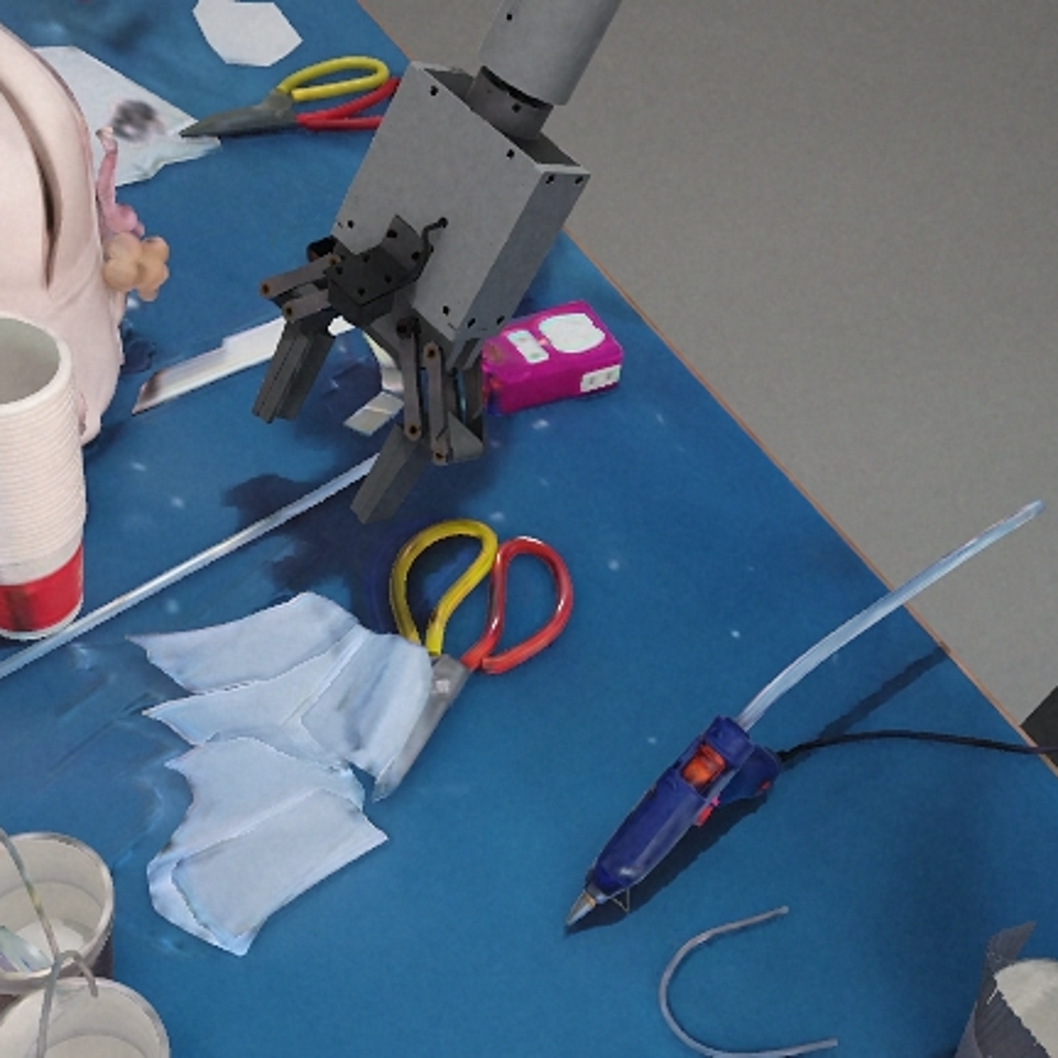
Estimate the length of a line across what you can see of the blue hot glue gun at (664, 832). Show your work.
True span ≈ 10.7 cm
Opposite edges: (597, 903), (751, 742)
Apparent span = sqrt((751 - 597)^2 + (903 - 742)^2) = 223 px
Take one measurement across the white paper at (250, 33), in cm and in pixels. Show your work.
True span ≈ 7.6 cm
Opposite edges: (203, 33), (296, 33)
Apparent span = 296 - 203 = 93 px
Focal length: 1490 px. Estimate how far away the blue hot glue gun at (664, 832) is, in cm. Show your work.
Distance = focal length * true span / apparent span = 1490 * 10.7 / 223 = 71.5 cm
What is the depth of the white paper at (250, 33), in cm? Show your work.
Distance = focal length * true span / apparent span = 1490 * 7.6 / 93 = 121.8 cm
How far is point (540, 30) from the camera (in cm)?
64.1
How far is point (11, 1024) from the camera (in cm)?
59.8
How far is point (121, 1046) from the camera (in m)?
0.64
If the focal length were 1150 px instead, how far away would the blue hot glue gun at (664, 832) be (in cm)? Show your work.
Distance = focal length * true span / apparent span = 1150 * 10.7 / 223 = 55.2 cm
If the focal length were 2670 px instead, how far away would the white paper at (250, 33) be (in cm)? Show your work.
Distance = focal length * true span / apparent span = 2670 * 7.6 / 93 = 218.2 cm
